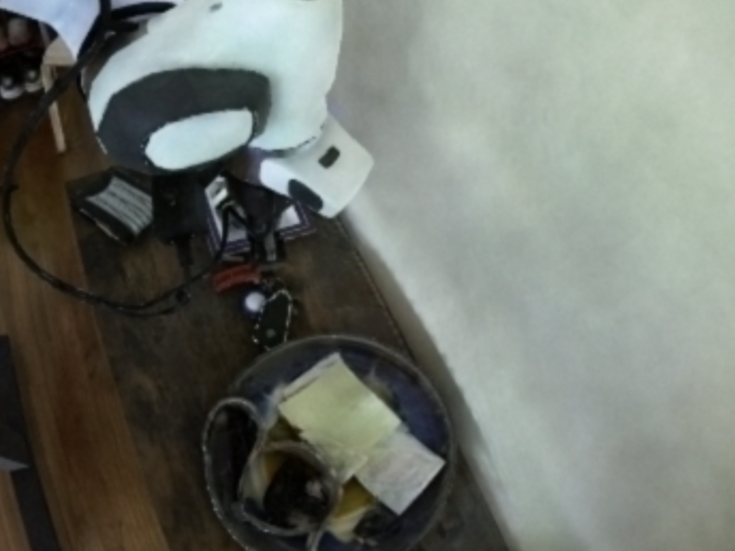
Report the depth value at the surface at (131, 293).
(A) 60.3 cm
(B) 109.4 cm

(A)

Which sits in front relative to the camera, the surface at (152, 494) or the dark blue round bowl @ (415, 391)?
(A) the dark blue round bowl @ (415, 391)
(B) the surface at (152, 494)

(B)

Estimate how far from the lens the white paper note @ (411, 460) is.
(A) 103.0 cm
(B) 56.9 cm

(B)

